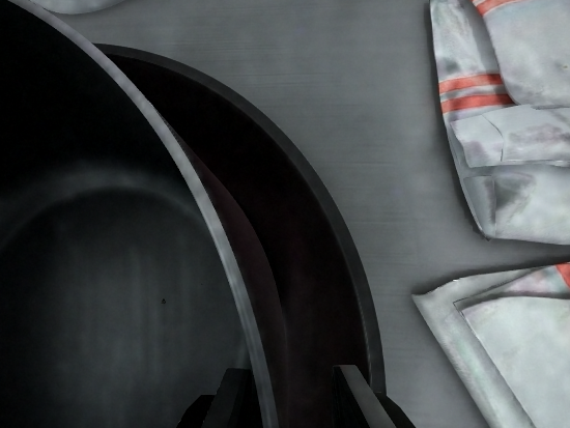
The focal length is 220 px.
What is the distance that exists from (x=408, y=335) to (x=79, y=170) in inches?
9.52

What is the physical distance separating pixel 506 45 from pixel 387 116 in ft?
0.256

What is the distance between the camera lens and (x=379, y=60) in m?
0.170

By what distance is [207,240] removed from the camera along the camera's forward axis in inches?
5.50

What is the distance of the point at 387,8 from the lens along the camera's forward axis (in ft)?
0.581

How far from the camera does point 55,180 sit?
14.3cm

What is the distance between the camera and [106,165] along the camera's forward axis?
142 millimetres

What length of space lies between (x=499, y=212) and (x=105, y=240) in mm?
245

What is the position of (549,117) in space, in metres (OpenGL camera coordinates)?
(0.146, 0.053, -0.127)

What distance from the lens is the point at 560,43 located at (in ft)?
0.468

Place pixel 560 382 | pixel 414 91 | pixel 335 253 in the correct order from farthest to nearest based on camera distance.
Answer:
pixel 414 91 → pixel 560 382 → pixel 335 253

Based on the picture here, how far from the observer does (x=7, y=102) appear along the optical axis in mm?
98

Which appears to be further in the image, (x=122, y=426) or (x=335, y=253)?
(x=122, y=426)

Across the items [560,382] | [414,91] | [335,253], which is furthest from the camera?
[414,91]

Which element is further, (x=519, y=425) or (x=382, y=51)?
(x=382, y=51)

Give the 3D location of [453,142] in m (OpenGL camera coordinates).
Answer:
(0.110, 0.047, -0.148)

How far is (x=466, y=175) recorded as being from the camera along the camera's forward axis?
14.0cm

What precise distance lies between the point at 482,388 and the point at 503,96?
179 millimetres

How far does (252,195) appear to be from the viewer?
139 millimetres

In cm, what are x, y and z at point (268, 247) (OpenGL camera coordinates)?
(-1.1, -2.2, -14.0)

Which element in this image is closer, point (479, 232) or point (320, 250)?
point (320, 250)

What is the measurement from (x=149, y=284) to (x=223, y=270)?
49 mm

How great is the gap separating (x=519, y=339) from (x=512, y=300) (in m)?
0.020
